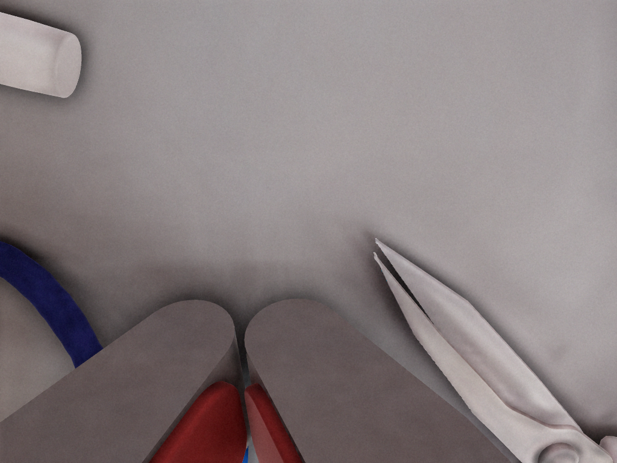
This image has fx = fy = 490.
distance camera the dark blue pipe cleaner at [46, 286]
Answer: The camera is 0.104 m from the dark blue pipe cleaner at [46, 286].
How long would a straight line from the dark blue pipe cleaner at [46, 286] to the white rod at [21, 59] be?
Answer: That's roughly 0.047 m.
Give the depth of the white rod at [21, 59] relative to the camera.
Answer: Looks like 0.083 m.
Tell me how far into the scene the scissors at [511, 416] sits, measured from the camera.
Answer: That's 0.115 m.
From this vantage point, how far off is the point at [289, 203]?
Answer: Maybe 0.106 m.
the point at [244, 127] further than 0.051 m from cam
Write 1 for yes and 0 for no.
Answer: 1
